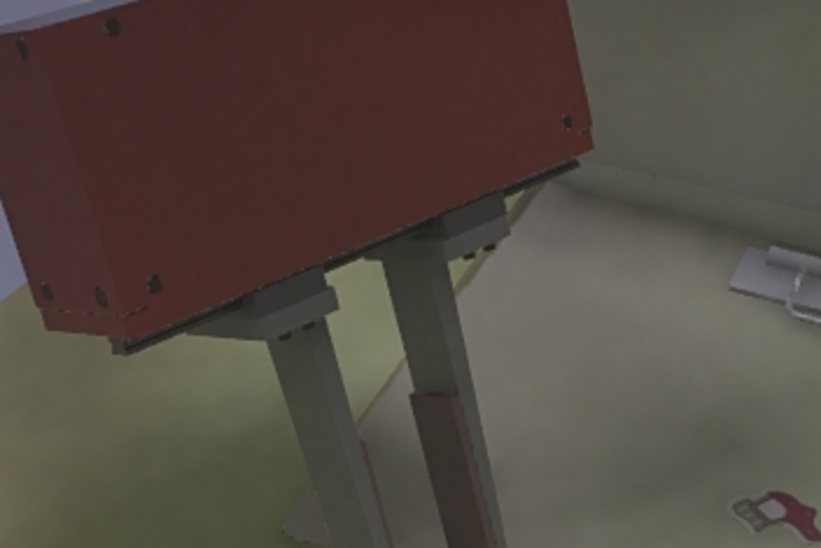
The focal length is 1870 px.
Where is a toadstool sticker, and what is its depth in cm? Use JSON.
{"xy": [768, 511], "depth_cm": 63.6}
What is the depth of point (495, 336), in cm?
69.7
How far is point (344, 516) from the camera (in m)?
0.520
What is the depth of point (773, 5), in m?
0.690
